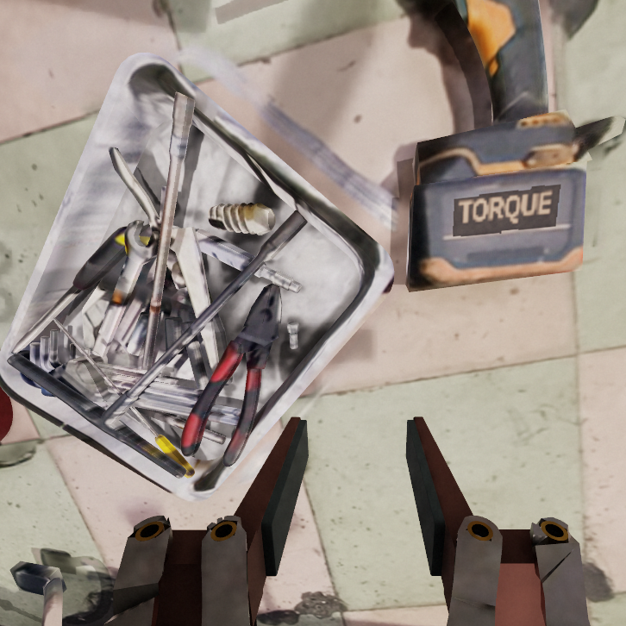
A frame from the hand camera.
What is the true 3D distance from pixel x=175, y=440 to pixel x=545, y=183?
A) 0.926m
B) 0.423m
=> B
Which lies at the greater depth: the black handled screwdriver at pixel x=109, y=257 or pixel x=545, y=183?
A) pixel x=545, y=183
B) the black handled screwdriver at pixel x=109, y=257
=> B
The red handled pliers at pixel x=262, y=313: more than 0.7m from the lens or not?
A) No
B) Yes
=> A
